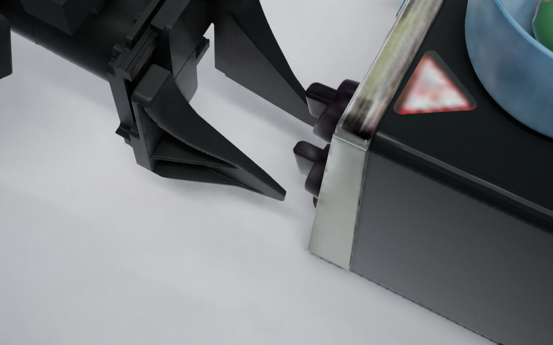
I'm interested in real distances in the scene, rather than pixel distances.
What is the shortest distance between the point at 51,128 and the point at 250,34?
0.665 ft

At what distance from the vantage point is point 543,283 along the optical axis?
382 mm

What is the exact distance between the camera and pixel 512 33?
0.294m

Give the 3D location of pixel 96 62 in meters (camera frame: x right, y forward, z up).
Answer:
(-0.095, 0.440, 0.058)

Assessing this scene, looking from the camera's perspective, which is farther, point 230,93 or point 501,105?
point 230,93

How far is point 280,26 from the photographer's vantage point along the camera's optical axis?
0.609 m

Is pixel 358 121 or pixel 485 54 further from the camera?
pixel 358 121

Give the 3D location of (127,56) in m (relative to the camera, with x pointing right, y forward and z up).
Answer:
(-0.073, 0.404, 0.056)

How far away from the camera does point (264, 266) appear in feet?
1.766

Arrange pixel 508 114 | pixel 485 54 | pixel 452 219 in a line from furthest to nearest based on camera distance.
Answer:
pixel 452 219 → pixel 508 114 → pixel 485 54

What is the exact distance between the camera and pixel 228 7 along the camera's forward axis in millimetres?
436

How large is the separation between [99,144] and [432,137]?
0.300 m

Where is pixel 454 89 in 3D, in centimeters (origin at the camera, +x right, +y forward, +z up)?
(7.6, 35.2, 3.5)

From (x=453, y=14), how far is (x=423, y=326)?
0.225 meters

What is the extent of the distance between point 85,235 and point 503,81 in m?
0.323

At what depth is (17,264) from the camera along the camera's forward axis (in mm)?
545

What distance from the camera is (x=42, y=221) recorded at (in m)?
0.557

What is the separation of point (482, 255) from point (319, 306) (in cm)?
16.0

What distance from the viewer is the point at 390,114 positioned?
34.9 centimetres

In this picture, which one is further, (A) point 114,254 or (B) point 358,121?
(A) point 114,254

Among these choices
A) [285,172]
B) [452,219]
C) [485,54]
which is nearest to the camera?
[485,54]

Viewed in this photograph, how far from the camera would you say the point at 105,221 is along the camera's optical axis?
1.821ft

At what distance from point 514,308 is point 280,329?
15.5cm
